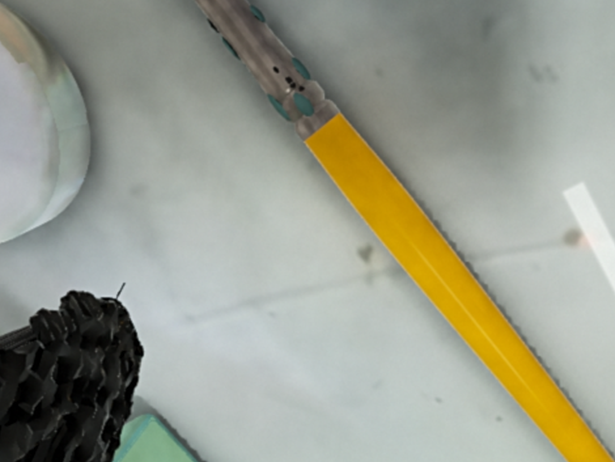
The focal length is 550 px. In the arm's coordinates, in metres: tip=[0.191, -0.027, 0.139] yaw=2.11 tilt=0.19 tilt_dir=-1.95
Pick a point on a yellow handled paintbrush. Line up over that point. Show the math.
Yellow handled paintbrush: pixel (292, 89)
Spot straight below the gripper: (402, 219)
Gap right in the image ≈ -0.027 m
Gap up in the image ≈ 0.033 m
Image right, in the arm's axes = (cos(yaw), sin(yaw)) = (cos(2.11), sin(2.11)) = (-0.513, 0.858)
Image up, in the arm's axes = (-sin(yaw), cos(yaw)) = (-0.858, -0.513)
Move = gap right × image right + gap up × image up = -0.027 × (-0.513, 0.858) + 0.033 × (-0.858, -0.513) = (-0.014, -0.040) m
Goal = tip + move = (0.191, -0.027) + (-0.014, -0.040) = (0.177, -0.067) m
Length of the move = √((-0.014)² + (-0.040)²) = 0.042 m
Lined up before the move (within 0.02 m)? 0.042 ≥ 0.02, so no
